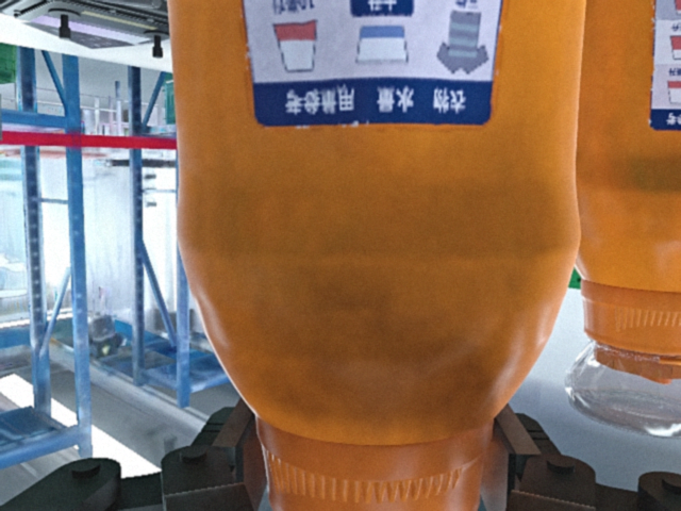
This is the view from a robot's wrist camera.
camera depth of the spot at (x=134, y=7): 632 mm.
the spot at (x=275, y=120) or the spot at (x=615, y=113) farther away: The spot at (x=615, y=113).
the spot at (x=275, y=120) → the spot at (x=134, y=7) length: 620 mm.
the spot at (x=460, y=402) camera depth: 106 mm.
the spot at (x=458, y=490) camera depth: 120 mm.
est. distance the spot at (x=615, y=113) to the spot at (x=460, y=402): 156 mm.
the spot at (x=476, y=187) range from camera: 103 mm.
